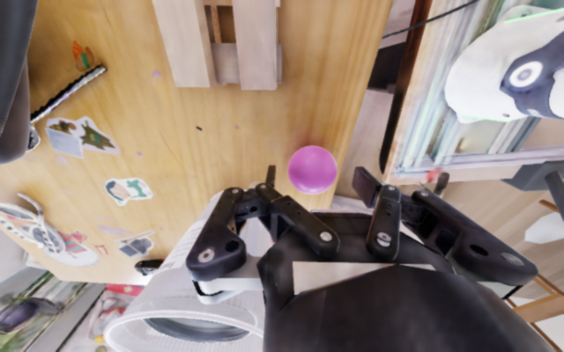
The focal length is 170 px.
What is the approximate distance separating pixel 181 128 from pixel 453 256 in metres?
0.227

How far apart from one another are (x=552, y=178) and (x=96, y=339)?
207.0 centimetres

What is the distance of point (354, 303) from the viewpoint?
1.41 inches

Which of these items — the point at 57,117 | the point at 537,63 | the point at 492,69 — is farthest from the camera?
the point at 492,69

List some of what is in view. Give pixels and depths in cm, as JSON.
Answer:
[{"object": "thin rod", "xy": [58, 96], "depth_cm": 15.2}, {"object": "pink toy ball", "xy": [303, 172], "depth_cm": 14.9}, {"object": "wooden block", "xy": [251, 33], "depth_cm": 10.1}]

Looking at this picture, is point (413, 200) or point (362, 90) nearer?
point (413, 200)

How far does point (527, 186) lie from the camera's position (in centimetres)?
46.3

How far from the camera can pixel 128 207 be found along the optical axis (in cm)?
23.5

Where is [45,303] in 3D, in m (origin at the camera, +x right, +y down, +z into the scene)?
(-1.492, 0.803, 1.050)

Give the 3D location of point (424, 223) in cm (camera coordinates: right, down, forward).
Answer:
(10.1, 3.3, 11.8)

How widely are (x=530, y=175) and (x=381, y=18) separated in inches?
27.33

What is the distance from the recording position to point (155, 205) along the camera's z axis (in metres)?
0.233

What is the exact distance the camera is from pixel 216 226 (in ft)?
0.269

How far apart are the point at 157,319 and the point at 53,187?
0.767 feet

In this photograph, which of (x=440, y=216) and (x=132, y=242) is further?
(x=132, y=242)

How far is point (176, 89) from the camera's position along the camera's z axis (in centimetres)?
15.7

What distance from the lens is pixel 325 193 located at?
0.218 meters

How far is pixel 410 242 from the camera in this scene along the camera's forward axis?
3.08 inches
